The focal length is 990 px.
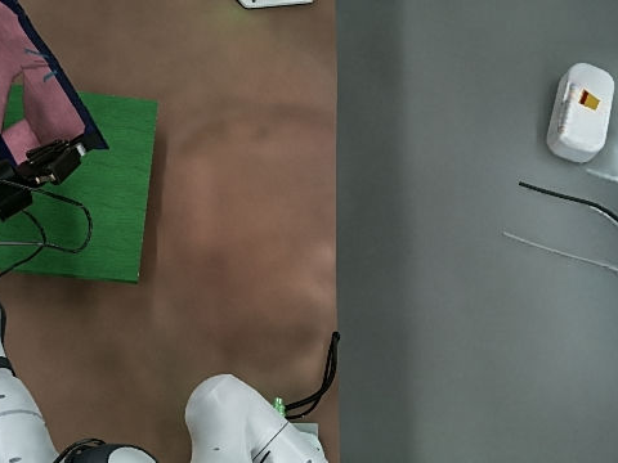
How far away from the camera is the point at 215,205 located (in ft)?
6.239

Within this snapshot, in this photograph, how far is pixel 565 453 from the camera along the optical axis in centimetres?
259.7

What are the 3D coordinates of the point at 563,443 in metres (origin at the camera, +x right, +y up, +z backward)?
(0.662, -0.552, -2.606)

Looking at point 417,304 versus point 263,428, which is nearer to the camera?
point 263,428

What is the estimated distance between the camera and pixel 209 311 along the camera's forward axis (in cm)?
182.5

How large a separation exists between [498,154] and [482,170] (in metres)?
0.075

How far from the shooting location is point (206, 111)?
6.460ft

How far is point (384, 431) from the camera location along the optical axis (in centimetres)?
253.6

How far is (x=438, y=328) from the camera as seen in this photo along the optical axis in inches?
104.71

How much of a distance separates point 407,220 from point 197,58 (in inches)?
37.61

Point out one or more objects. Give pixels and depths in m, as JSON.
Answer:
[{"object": "white rounded box", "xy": [574, 104], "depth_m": 2.875}]

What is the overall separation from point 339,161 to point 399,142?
0.191m

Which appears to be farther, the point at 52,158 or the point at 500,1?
the point at 500,1

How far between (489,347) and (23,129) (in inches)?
56.02

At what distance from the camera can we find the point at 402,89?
2903mm

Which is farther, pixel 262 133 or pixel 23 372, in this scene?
pixel 262 133

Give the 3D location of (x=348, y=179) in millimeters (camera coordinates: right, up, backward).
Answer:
(109, 145, -2771)

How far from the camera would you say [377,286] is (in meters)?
2.673
